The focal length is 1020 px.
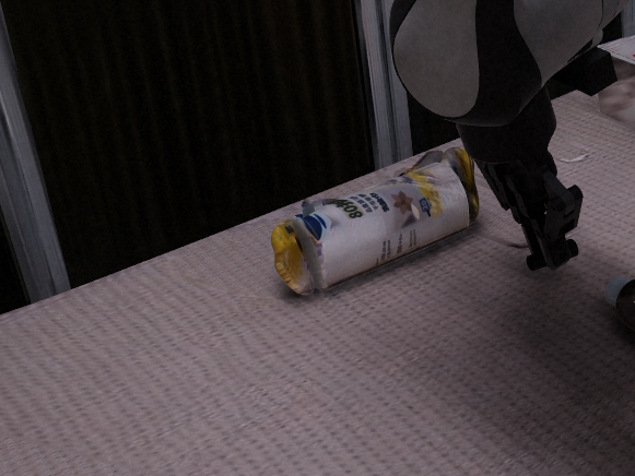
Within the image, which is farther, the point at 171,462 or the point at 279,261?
the point at 279,261

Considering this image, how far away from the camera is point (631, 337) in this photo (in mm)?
773

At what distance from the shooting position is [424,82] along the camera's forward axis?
58.9 centimetres

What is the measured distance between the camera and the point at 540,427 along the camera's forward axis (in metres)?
0.702

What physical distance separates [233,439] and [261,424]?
0.077 ft

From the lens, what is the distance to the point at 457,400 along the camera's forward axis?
0.741m

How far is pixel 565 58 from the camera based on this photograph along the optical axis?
0.604 m

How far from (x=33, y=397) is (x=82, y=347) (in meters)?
0.067

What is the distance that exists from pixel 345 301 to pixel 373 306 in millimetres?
26

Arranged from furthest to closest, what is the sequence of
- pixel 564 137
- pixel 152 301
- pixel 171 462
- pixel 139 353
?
1. pixel 564 137
2. pixel 152 301
3. pixel 139 353
4. pixel 171 462

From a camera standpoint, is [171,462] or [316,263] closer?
[171,462]

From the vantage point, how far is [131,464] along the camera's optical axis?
73.6cm

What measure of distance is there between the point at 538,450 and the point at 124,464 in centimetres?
28.9

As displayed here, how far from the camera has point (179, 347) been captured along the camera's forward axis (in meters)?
0.854

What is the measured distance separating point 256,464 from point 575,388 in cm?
23.3

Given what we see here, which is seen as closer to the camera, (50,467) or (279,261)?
(50,467)

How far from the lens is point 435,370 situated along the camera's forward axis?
0.775 m

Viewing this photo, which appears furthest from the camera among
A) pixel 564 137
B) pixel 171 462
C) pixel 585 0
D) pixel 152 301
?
pixel 564 137

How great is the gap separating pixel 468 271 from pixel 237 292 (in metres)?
0.206

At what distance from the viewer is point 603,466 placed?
2.164ft

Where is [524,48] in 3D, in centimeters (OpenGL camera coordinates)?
(11.6, 10.7, -56.1)

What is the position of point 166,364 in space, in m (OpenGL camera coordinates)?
(-0.120, -0.101, -0.837)

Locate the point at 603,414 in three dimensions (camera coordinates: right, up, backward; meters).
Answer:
(0.199, -0.123, -0.703)
